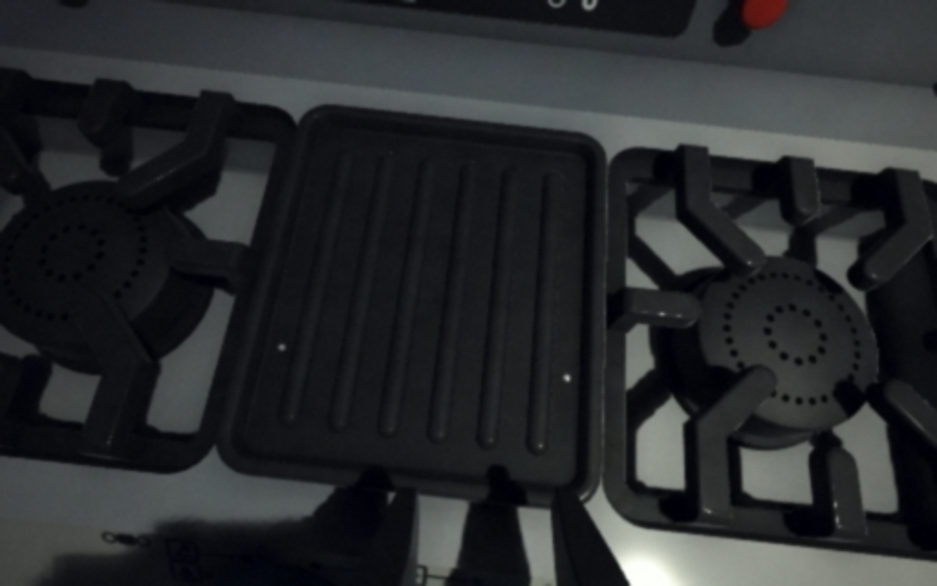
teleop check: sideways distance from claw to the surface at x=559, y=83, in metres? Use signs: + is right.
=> +0.030
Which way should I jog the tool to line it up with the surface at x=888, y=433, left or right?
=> right
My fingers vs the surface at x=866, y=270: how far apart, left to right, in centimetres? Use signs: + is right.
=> +11.8
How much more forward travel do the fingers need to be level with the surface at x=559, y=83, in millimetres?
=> 138
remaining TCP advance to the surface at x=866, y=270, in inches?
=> 2.7
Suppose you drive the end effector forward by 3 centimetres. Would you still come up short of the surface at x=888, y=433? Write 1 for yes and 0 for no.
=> 1
